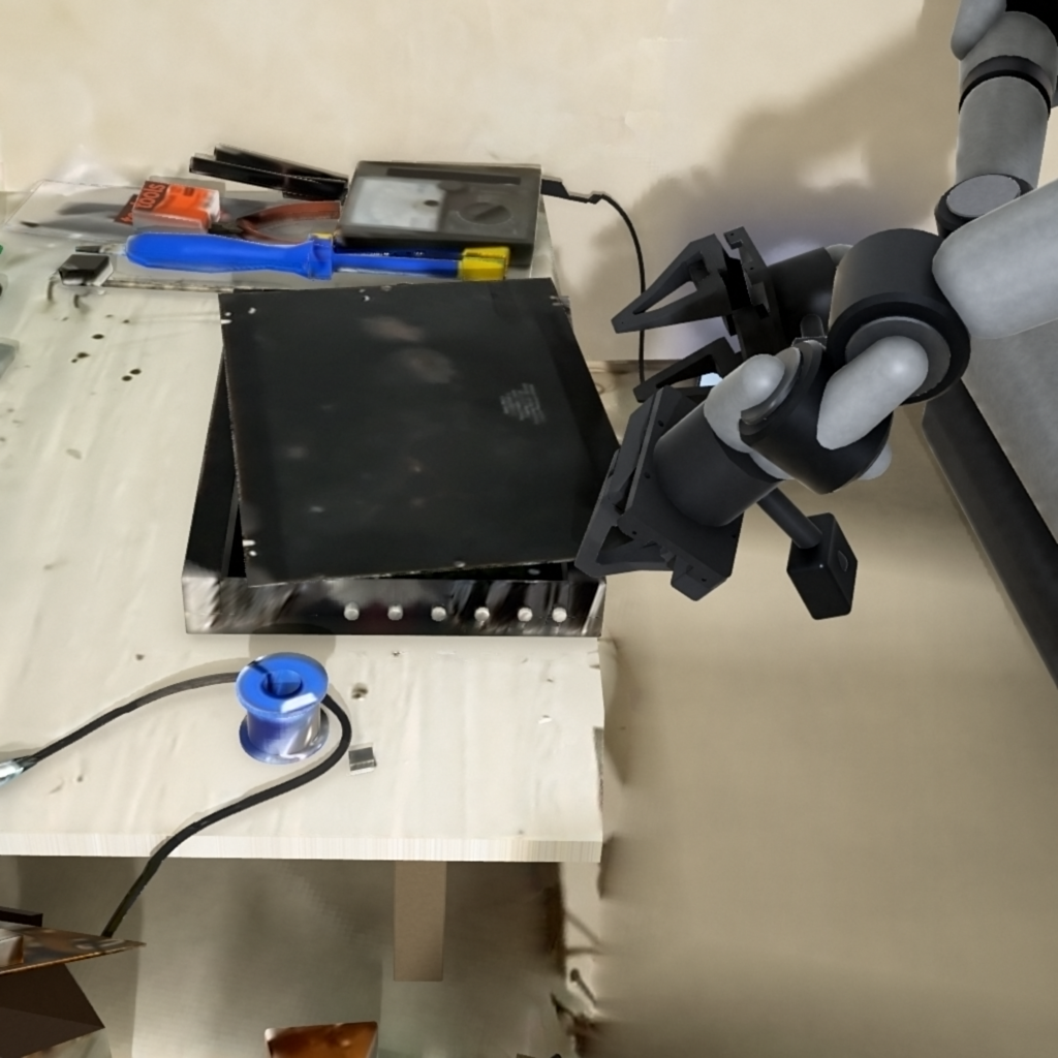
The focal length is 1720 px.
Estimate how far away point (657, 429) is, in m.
0.899
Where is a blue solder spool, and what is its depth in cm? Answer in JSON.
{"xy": [269, 723], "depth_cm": 91.9}
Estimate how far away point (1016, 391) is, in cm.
127.1
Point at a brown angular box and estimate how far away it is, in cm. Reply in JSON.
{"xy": [60, 950], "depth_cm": 85.2}
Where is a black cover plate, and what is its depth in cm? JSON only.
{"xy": [418, 399], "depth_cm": 113.7}
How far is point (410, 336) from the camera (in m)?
1.200
